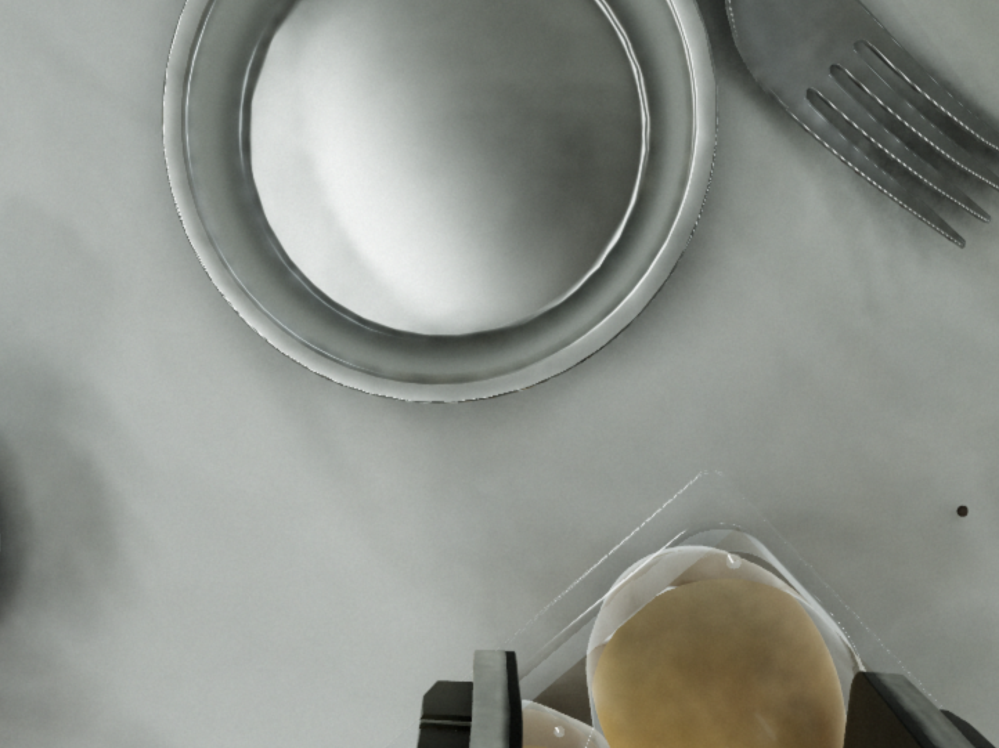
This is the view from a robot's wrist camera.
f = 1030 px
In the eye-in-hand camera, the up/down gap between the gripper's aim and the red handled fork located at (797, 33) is 4.4 inches up.
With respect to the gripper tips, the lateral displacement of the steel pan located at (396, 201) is 1.9 inches to the left.
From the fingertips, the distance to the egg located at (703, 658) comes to 0.5 inches.
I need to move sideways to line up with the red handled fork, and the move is 1.2 inches to the right.
